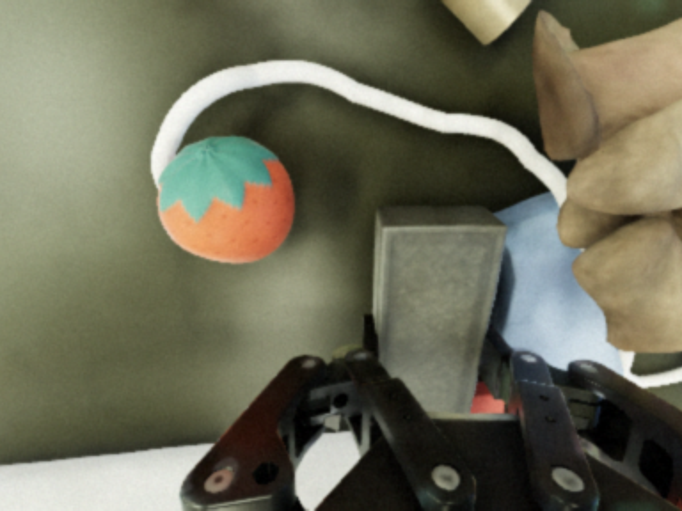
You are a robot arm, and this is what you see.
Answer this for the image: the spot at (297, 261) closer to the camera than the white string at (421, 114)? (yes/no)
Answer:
no
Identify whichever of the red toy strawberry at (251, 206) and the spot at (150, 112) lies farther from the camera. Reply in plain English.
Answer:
Checking the red toy strawberry at (251, 206) against the spot at (150, 112), the farther from the camera turns out to be the spot at (150, 112).
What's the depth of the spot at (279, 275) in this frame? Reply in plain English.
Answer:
The range from the camera to the spot at (279, 275) is 16.4 centimetres.
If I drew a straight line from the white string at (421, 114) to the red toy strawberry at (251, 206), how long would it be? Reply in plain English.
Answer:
Measured point to point, the white string at (421, 114) and the red toy strawberry at (251, 206) are 7.0 centimetres apart.
